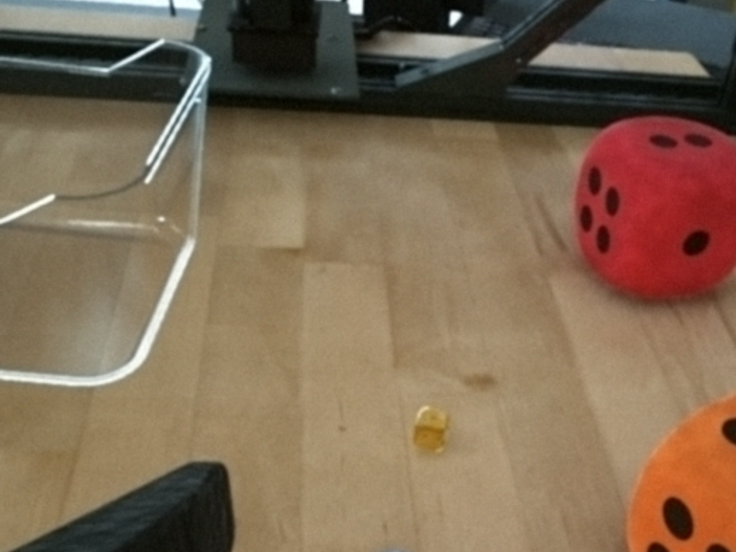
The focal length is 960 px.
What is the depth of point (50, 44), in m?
0.701
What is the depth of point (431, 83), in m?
0.696
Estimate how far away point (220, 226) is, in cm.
56.3
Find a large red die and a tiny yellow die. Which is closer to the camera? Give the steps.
Large red die: at (684, 178), depth ≈ 50.3 cm
Tiny yellow die: at (431, 430), depth ≈ 42.3 cm
Comparison: 42.3 < 50.3
Closer: tiny yellow die
